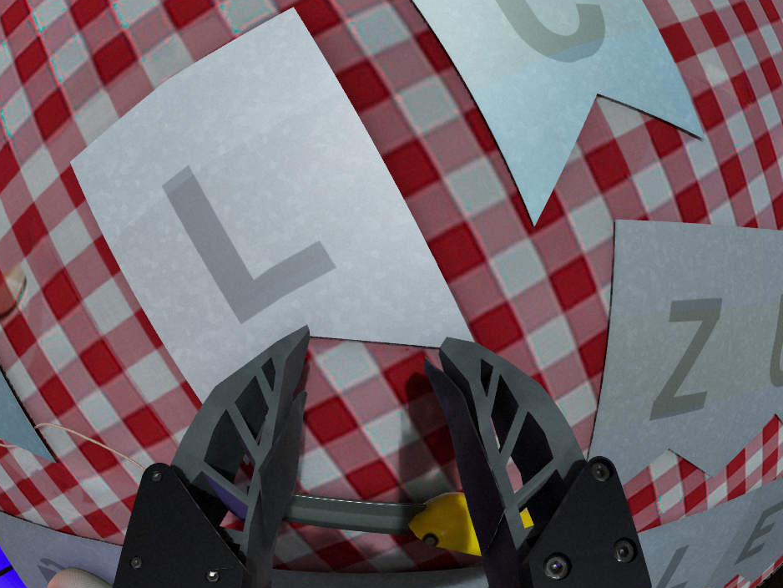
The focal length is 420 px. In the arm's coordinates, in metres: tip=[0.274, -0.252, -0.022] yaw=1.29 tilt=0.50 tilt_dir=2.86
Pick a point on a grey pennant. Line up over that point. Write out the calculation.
Grey pennant: pixel (711, 304)
Where the gripper would land: (369, 326)
Error right in the image ≈ 0.179 m
Error up in the image ≈ 0.008 m
Image right, in the arm's axes = (cos(yaw), sin(yaw)) = (cos(1.29), sin(1.29)) = (0.277, 0.961)
Image up, in the arm's axes = (-sin(yaw), cos(yaw)) = (-0.961, 0.277)
Move = error right × image right + error up × image up = 0.179 × (0.277, 0.961) + 0.008 × (-0.961, 0.277) = (0.042, 0.174) m
Target = tip + move = (0.274, -0.252) + (0.042, 0.174) = (0.316, -0.078) m
Length of the move = √(0.042² + 0.174²) = 0.179 m
Already lined up (within 0.02 m)? 0.179 ≥ 0.02, so no
